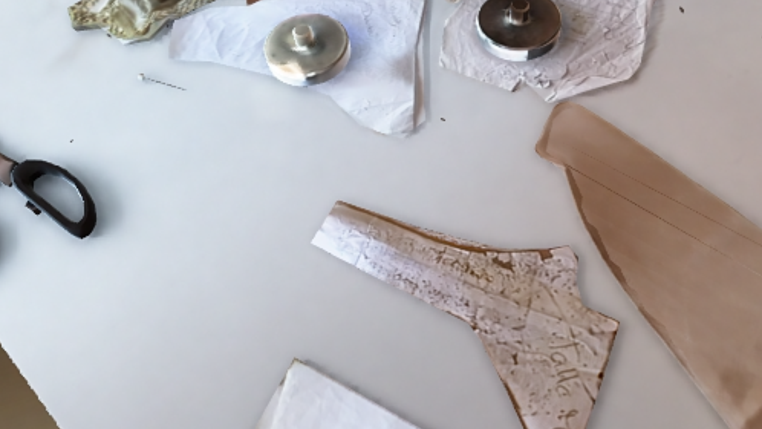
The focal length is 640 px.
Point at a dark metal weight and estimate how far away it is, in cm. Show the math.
Location: (508, 32)
Edges: (476, 25), (561, 25)
Size in pixels = 561 - 476 = 85 px
Actual size ≈ 6.8 cm
Distance from the camera = focal length × actual size / size in pixels = 640 × 6.8 / 85 = 51.2 cm
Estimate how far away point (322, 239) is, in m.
0.45
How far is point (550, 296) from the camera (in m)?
0.42
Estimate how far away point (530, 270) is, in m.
0.43
